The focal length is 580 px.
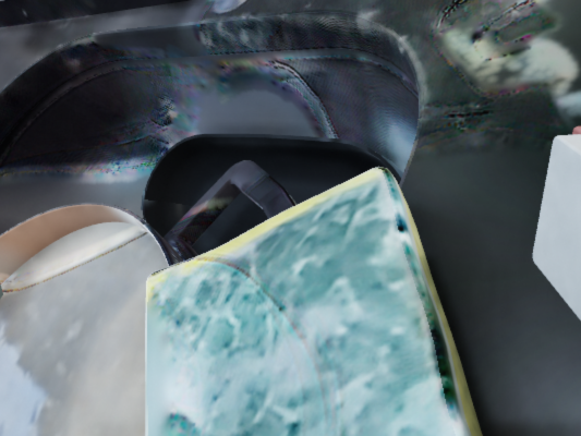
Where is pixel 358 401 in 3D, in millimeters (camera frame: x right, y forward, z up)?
(14, 124, -39)

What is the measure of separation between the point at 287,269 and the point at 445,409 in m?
0.052

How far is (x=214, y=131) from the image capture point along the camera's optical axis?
1.251 ft

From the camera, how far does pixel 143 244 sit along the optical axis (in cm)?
28.6

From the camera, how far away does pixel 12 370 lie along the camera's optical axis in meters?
0.290

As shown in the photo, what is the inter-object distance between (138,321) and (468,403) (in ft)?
0.543

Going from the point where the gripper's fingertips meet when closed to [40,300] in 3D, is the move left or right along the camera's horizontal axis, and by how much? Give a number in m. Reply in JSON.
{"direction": "left", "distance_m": 0.130}

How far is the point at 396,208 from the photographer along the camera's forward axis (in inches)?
5.74

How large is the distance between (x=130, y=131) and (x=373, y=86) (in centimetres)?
19.6

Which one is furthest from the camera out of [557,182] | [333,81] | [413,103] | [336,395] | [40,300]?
[40,300]

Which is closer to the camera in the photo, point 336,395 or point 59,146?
point 336,395

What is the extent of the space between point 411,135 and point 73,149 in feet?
0.764

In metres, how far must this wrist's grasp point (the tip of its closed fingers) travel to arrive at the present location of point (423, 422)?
0.064

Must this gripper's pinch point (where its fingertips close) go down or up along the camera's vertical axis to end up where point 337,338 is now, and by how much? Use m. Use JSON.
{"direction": "down", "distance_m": 0.029}

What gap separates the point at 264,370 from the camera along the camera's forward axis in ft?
0.463

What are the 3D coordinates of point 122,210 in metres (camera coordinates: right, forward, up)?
(-0.083, 0.290, 0.004)

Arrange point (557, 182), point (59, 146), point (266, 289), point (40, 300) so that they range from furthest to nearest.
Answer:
point (59, 146) > point (40, 300) > point (266, 289) > point (557, 182)

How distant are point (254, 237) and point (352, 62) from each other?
136mm

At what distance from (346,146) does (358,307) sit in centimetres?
19.4

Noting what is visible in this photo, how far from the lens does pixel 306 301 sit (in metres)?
0.141

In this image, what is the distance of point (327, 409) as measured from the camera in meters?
0.127

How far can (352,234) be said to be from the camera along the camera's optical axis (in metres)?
0.145

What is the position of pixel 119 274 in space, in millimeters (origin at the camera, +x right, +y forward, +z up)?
(-83, 283, -27)

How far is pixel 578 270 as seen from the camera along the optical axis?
6.7 centimetres

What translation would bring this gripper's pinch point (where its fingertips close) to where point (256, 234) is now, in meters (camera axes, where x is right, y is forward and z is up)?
(-0.007, 0.091, -0.006)

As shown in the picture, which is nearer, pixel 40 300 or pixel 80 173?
pixel 40 300
